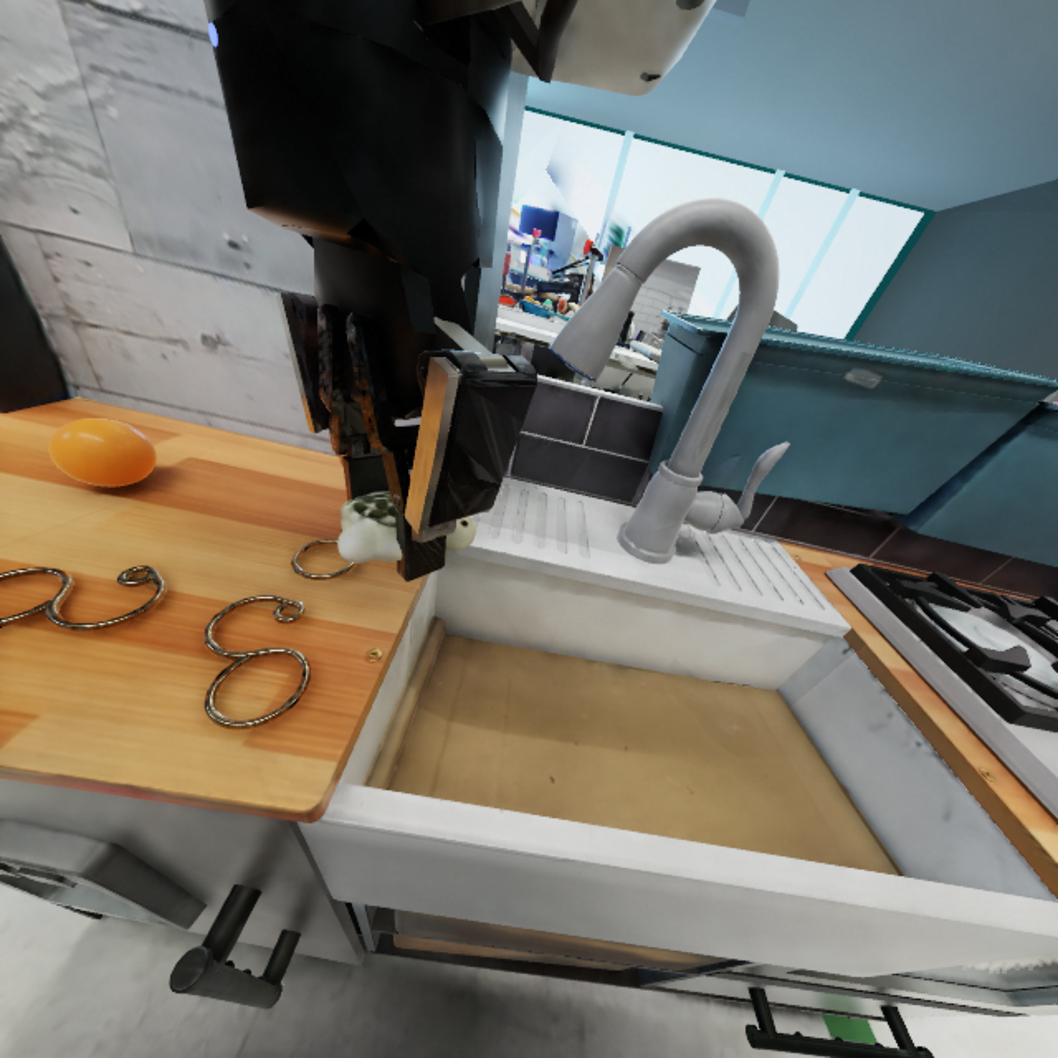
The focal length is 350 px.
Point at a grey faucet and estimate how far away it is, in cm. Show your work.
Position in the image: (657, 506)
Edges: (645, 561), (700, 474)
Apparent span = sqrt((700 - 645)^2 + (561 - 474)^2) = 103 px
True span ≈ 7.9 cm
Distance = focal length * true span / apparent span = 350 * 7.9 / 103 = 26.8 cm
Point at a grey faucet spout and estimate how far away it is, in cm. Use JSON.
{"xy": [662, 233], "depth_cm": 18.8}
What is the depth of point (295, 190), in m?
0.086
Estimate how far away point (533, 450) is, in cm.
33.7
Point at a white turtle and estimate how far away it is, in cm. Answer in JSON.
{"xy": [374, 533], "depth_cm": 15.1}
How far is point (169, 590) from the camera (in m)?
0.177
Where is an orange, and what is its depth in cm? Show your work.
Position in the image: (83, 457)
Edges: (103, 418), (103, 485)
Apparent span = 485 - 418 = 67 px
True span ≈ 4.0 cm
Distance = focal length * true span / apparent span = 350 * 4.0 / 67 = 20.9 cm
